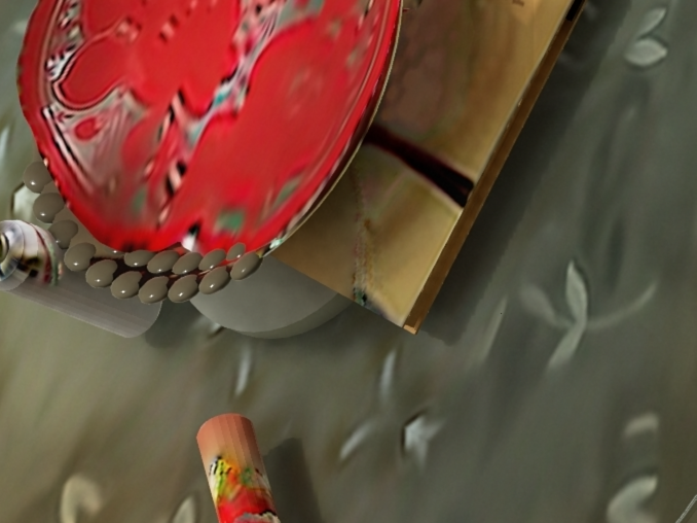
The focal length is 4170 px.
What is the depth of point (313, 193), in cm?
257.0
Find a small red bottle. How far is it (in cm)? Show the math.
Location: (219, 443)
Endpoints: (211, 494), (268, 479)
Size in pixels = sqrt((268 - 211)**2 + (494 - 479)**2) = 59 px
Actual size ~ 3.7 cm
Depth = focal length * actual size / size in pixels = 4170 * 3.7 / 59 = 261.5 cm
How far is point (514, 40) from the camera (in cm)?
261.0
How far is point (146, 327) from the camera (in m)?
2.79
